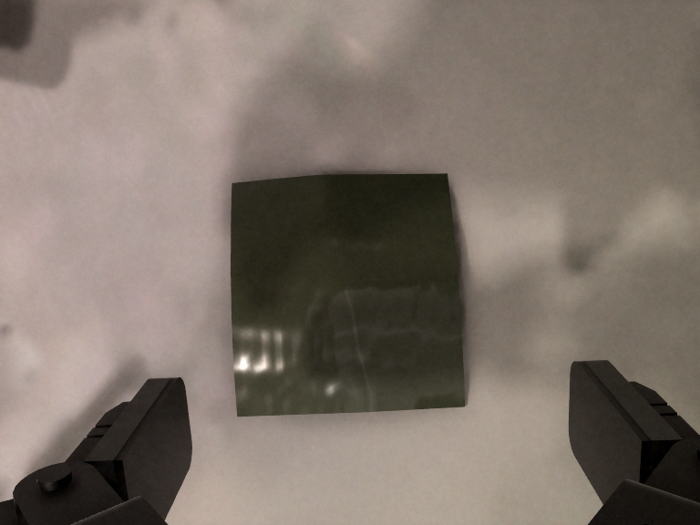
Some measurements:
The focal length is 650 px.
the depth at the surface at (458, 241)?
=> Around 20.2 centimeters
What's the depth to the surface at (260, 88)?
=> Around 21.3 centimeters
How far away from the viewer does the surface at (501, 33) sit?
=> Around 21.3 centimeters
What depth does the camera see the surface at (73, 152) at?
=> Around 21.1 centimeters
